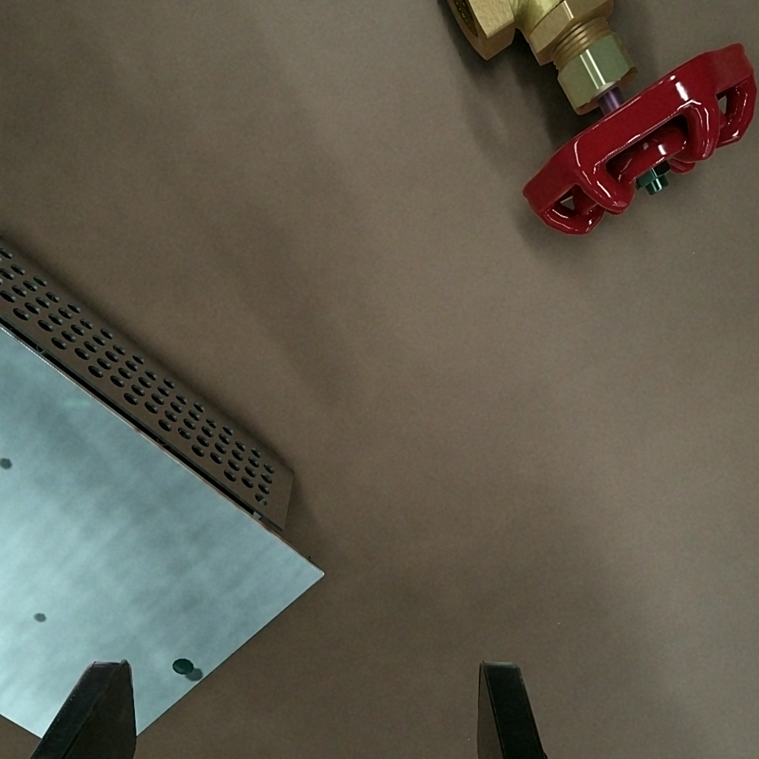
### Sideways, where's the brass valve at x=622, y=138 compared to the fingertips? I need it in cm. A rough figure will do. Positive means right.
6

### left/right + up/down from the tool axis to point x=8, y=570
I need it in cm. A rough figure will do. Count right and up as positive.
[-8, 0]

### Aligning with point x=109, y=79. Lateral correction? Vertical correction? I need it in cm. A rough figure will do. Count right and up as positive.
[-6, 13]

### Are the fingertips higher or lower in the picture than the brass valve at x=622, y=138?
lower

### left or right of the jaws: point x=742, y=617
right

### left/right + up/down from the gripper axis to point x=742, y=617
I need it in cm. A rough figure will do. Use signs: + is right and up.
[14, -4]

